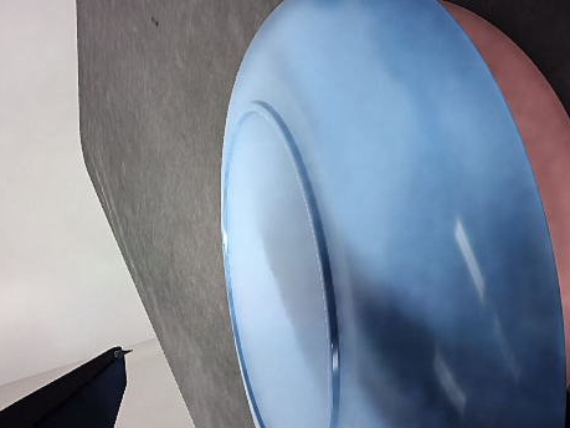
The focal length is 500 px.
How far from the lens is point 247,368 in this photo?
0.677ft

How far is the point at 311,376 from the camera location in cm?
13.1

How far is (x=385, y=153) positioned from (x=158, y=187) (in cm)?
42.8

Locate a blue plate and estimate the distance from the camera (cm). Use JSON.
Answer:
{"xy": [342, 341], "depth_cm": 10.9}

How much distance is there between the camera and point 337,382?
0.369 ft

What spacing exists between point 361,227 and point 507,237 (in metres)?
0.027

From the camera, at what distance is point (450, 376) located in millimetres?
87

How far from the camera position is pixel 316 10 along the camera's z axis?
12.6cm

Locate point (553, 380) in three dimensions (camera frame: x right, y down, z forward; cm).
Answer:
(4.6, 2.9, 8.3)

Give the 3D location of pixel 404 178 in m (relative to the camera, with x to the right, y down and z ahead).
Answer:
(0.022, -0.007, 0.092)

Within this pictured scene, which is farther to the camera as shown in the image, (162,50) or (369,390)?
(162,50)

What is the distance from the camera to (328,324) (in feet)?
0.366

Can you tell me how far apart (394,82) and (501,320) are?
49 mm

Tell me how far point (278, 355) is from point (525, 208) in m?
0.098

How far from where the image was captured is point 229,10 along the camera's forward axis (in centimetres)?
32.0

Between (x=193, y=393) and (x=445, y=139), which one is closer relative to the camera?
(x=445, y=139)

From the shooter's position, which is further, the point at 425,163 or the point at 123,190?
the point at 123,190

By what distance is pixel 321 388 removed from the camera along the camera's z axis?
0.409 ft
